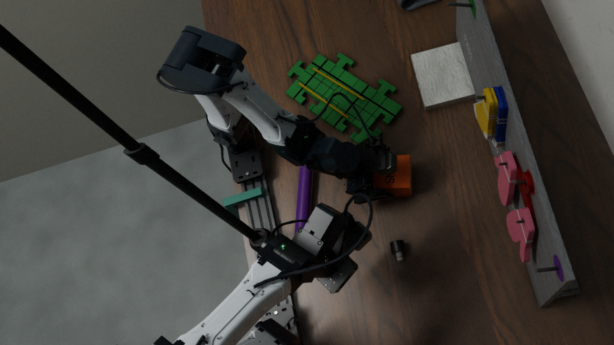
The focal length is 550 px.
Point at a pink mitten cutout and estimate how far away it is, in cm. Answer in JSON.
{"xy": [525, 228], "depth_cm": 96.0}
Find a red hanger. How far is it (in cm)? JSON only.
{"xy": [527, 199], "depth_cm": 94.7}
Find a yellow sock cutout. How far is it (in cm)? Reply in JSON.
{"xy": [483, 116], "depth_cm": 102.6}
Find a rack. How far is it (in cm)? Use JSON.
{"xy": [477, 64], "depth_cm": 114.1}
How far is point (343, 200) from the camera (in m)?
1.25
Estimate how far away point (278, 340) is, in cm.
98.6
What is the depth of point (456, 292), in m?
1.15
